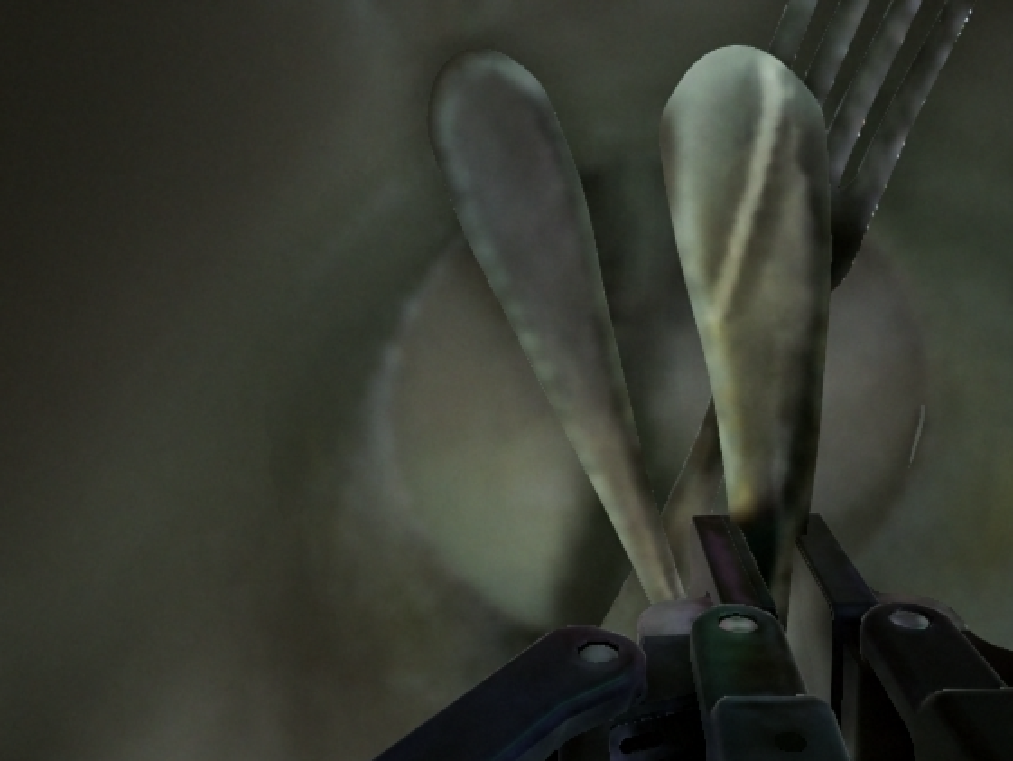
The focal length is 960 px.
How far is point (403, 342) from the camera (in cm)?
21.6
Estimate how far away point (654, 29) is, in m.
0.17
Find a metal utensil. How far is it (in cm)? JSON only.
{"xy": [768, 199], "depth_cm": 14.1}
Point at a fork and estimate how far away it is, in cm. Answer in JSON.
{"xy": [871, 183], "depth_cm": 16.2}
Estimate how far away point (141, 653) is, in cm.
18.5
